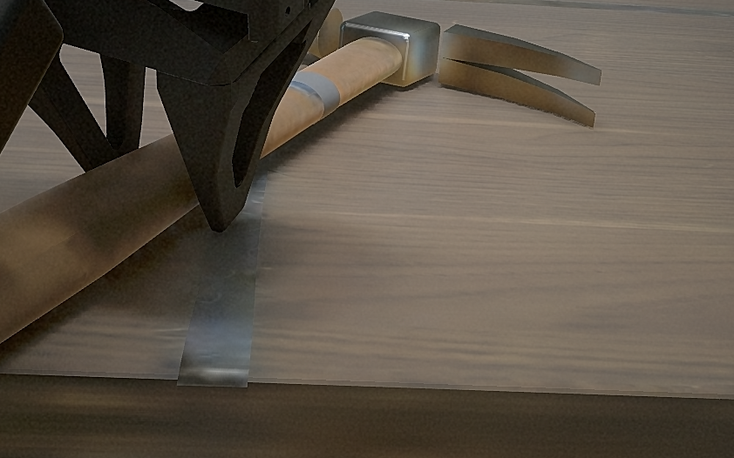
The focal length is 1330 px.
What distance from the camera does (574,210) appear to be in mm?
432

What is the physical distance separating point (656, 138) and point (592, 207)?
0.309ft

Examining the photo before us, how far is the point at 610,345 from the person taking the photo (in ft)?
1.11

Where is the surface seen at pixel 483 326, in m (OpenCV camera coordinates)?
(0.030, 0.025, 0.344)

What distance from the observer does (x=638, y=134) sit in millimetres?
520

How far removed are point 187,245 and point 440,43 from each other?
290 millimetres

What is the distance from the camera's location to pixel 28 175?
1.395 feet

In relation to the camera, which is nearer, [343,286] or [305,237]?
[343,286]

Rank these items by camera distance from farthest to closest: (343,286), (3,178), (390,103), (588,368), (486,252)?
(390,103) → (3,178) → (486,252) → (343,286) → (588,368)

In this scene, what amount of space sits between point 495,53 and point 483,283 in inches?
7.80

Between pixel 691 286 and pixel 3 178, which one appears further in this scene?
pixel 3 178

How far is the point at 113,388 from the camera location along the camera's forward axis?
0.31 meters

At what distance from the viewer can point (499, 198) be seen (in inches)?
17.21

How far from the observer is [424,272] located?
0.37m

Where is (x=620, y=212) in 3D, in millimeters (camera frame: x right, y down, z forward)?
(83, -6, 434)

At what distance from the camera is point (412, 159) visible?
46.9 centimetres

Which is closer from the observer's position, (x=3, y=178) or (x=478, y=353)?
(x=478, y=353)

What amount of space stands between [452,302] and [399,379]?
0.05m

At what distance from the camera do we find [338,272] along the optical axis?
1.215 ft

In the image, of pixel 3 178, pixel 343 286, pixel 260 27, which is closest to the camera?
pixel 260 27

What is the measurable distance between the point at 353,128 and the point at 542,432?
20.5cm

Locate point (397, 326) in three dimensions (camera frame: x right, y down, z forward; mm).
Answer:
(8, 25, 341)

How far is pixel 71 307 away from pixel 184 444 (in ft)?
0.16
